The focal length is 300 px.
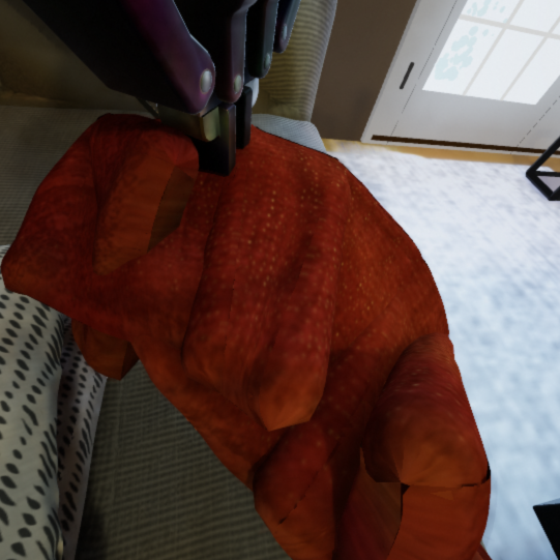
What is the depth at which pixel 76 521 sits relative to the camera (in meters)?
0.230

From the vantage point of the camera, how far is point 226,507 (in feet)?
0.912

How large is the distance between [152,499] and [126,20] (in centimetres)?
33.2

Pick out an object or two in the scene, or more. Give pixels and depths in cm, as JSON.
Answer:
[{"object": "red blanket", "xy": [375, 499], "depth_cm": 8.0}]

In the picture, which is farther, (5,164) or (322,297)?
(5,164)

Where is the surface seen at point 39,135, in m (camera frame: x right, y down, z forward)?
(-0.391, -0.243, 0.489)

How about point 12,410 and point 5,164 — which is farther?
point 5,164

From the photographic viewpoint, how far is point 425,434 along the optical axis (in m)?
0.071

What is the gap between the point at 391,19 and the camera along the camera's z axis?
1082mm

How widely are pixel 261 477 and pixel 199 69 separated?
0.395ft

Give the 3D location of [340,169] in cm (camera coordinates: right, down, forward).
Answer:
(2.9, -5.4, 13.7)

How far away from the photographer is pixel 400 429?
0.074 metres

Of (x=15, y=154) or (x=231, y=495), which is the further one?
(x=15, y=154)

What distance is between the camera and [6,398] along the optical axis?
17.4 centimetres

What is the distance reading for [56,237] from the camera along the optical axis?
0.108 metres

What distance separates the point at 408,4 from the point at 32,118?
52.42 inches

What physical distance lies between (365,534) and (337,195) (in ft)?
0.357

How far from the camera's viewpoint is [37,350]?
0.199 m
